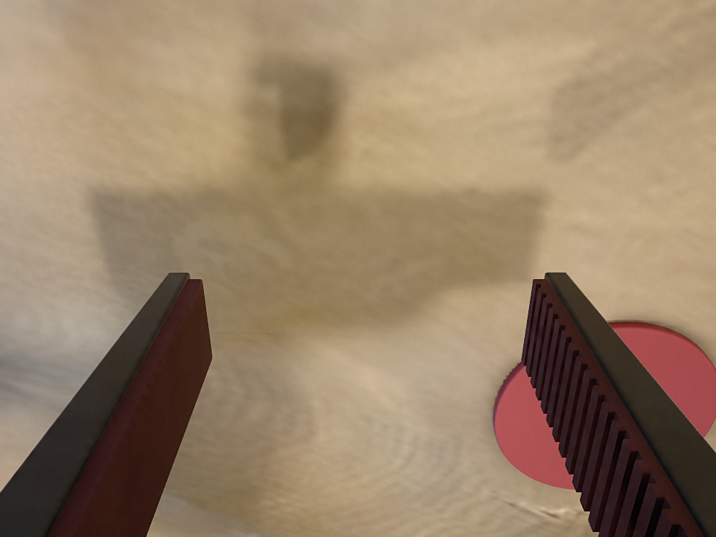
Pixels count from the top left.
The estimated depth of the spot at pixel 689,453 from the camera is 8.1cm.
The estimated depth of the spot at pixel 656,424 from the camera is 8.7cm.
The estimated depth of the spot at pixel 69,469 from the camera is 7.9cm.
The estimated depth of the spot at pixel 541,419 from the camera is 24.2cm.
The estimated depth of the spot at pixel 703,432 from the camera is 24.5cm.
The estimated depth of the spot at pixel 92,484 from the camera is 7.8cm.
